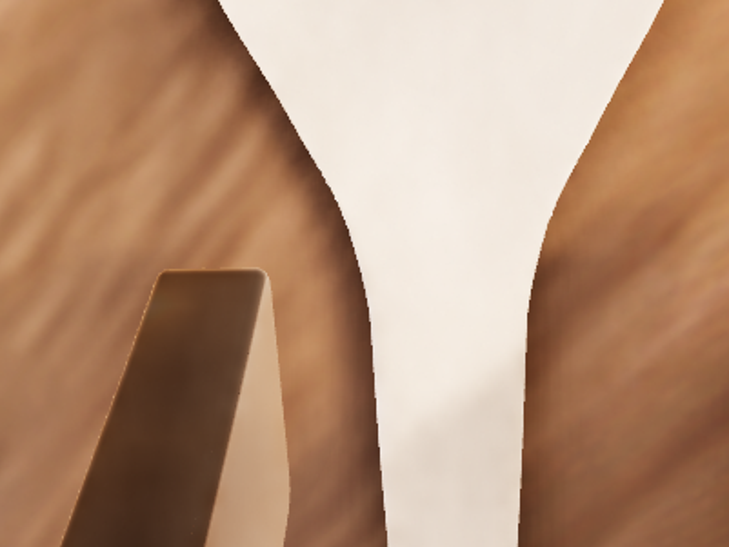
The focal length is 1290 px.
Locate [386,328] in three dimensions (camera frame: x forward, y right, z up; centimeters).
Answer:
(10.6, 0.2, -0.4)

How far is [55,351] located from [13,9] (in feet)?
0.11

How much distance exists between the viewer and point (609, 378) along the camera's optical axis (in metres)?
0.12

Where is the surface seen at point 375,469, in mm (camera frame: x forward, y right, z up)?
(128, 1, -19)

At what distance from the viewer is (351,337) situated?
12.0cm

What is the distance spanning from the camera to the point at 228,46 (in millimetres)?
105

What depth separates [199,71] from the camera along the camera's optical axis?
0.349 ft

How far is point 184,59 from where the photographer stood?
106 mm

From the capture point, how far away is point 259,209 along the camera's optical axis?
113mm

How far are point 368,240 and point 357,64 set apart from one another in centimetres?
1.4

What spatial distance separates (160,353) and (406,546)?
5.1 centimetres

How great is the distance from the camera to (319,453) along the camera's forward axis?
12.7 centimetres

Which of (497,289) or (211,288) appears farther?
(497,289)

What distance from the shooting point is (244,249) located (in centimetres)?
11.5

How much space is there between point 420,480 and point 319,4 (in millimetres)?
44

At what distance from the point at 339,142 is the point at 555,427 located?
4.0 centimetres

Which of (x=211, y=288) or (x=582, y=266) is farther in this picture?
(x=582, y=266)

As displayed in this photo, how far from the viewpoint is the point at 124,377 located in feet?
0.25

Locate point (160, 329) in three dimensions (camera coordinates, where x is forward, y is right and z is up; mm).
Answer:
(80, -12, -3)

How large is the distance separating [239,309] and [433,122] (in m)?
0.03
